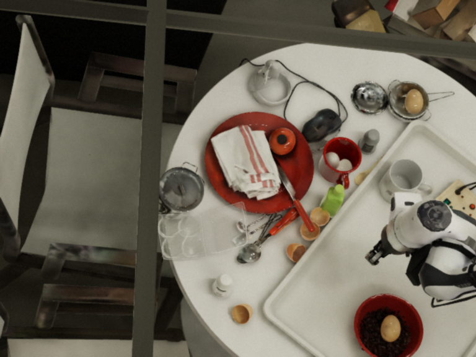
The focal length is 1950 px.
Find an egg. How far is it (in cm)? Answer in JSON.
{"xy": [394, 332], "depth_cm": 438.1}
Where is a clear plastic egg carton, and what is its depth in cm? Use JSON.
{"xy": [224, 225], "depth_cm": 443.9}
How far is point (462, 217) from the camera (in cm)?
407.1
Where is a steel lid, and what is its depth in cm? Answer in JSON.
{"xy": [370, 92], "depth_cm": 465.6}
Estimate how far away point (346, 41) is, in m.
2.398
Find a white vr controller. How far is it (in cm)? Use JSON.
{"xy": [269, 69], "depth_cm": 450.9}
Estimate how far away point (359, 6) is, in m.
4.829
